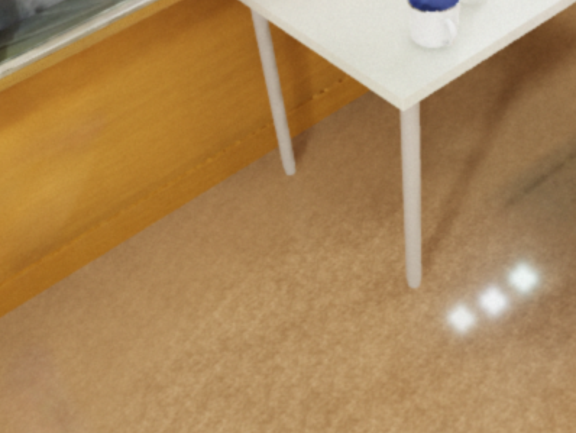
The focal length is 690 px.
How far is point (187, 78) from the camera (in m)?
1.974
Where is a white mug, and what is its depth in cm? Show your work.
Location: (433, 25)
Opposite edges: (409, 15), (458, 15)
Size in the image = 458 - 409 = 49 px
Real size ≈ 8.9 cm
Distance from the camera = focal length × real size / size in the image = 690 × 8.9 / 49 = 125.3 cm
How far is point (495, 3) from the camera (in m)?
1.396
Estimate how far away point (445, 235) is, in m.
1.946
